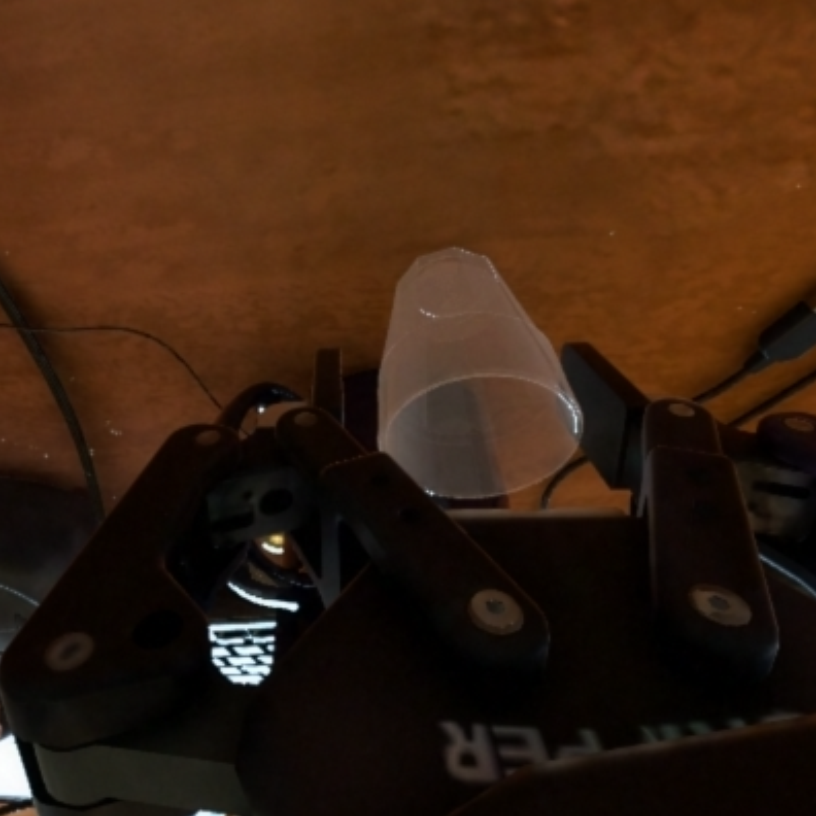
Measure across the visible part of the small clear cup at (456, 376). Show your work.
True size ≈ 7.0 cm
Edges: (409, 270), (507, 492)
Apparent size = √((507 − 409)² + (492 − 270)²) = 243 px
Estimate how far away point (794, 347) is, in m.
0.206
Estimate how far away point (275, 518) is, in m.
0.118
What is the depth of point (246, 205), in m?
0.183
